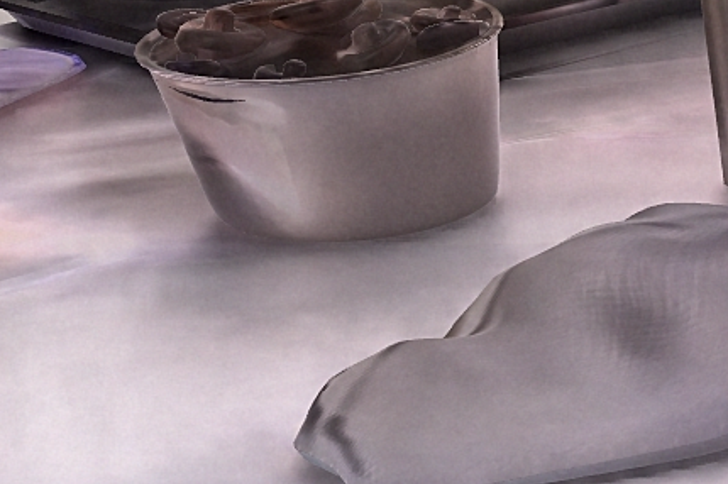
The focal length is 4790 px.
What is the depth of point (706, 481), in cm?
189.0
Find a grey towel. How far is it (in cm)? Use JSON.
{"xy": [684, 357], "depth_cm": 195.1}
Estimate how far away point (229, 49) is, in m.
2.253
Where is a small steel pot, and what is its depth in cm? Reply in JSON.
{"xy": [385, 121], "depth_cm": 222.1}
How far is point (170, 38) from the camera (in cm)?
230.9
